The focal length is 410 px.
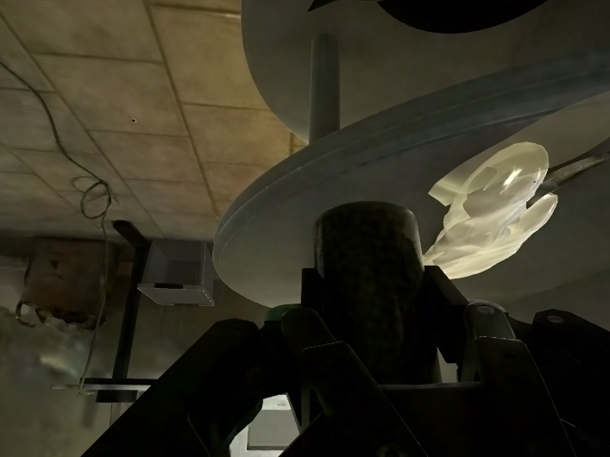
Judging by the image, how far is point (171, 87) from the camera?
3.435 ft

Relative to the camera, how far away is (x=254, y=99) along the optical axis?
1077 mm

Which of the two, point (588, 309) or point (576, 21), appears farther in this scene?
point (576, 21)

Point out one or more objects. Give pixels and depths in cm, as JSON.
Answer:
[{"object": "crumpled plastic packet", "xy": [498, 184], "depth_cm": 15.1}, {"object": "grey box", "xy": [189, 280], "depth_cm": 204.7}]

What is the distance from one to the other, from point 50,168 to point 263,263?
1456 millimetres

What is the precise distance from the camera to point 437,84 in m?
0.498

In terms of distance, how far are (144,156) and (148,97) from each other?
32.0cm

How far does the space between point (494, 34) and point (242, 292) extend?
377 mm

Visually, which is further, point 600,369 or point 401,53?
point 401,53

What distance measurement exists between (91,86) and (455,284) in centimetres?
105.3

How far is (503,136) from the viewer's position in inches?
5.90

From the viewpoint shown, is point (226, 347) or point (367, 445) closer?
point (367, 445)

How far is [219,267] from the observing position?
32.9 cm

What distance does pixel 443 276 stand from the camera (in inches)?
5.91

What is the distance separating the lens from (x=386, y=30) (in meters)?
0.426

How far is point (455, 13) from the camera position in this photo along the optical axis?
35.1 centimetres

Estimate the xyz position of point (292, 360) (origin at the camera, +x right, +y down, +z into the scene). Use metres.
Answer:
(-0.004, 0.038, 0.115)

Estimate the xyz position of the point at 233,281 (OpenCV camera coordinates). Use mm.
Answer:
(-64, 48, 367)
